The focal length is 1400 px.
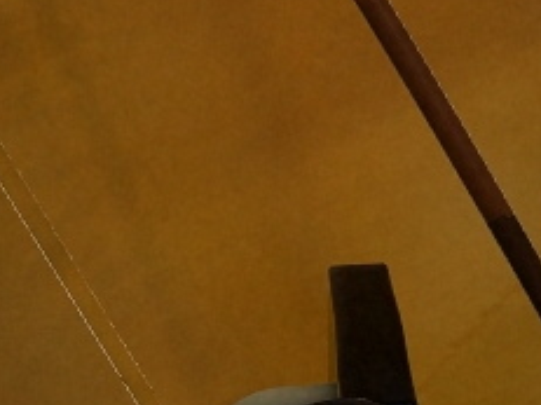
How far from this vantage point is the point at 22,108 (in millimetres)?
308

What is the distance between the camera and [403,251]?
0.348m

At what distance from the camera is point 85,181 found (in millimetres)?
318

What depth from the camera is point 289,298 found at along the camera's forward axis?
0.345 m

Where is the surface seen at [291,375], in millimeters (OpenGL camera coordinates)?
(5, -44, -354)

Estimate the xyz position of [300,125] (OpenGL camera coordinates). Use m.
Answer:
(0.007, 0.018, -0.326)

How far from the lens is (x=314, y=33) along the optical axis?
0.318 meters

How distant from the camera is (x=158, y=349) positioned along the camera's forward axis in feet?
1.119

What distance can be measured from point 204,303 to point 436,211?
6.2 cm

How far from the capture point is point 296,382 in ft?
1.166

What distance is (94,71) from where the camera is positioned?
308 millimetres

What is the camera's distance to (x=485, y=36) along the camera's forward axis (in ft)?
1.079

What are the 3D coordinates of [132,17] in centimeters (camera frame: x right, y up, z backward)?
(-3.0, 4.0, -30.5)

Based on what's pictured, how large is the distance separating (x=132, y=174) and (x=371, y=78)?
0.060 meters
